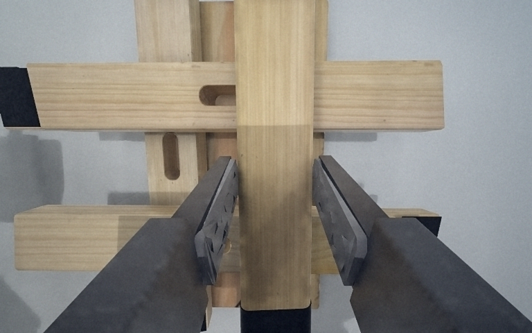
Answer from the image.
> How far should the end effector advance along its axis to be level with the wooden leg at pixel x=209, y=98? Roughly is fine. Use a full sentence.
For the fingertips to be even with the wooden leg at pixel x=209, y=98, the arm must advance 5 centimeters.
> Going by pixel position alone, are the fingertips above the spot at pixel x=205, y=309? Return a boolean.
True.
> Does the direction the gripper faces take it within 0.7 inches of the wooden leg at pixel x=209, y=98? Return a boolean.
False
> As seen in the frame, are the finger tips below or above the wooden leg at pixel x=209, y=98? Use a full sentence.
The finger tips appear below the wooden leg at pixel x=209, y=98 in the frame.
